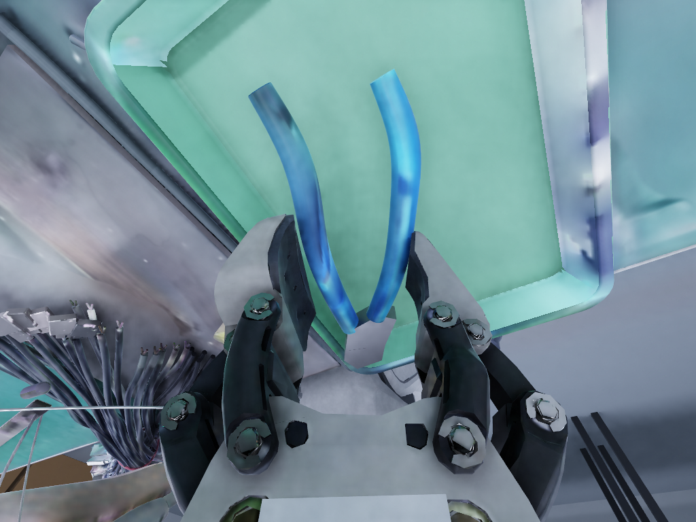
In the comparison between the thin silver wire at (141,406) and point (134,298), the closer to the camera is the thin silver wire at (141,406).
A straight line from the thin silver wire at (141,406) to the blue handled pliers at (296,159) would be 11 cm long.
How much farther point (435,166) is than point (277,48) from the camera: 3 cm.
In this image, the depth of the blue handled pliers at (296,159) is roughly 10 cm.
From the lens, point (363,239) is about 17 cm away.
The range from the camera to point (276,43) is 12 cm.
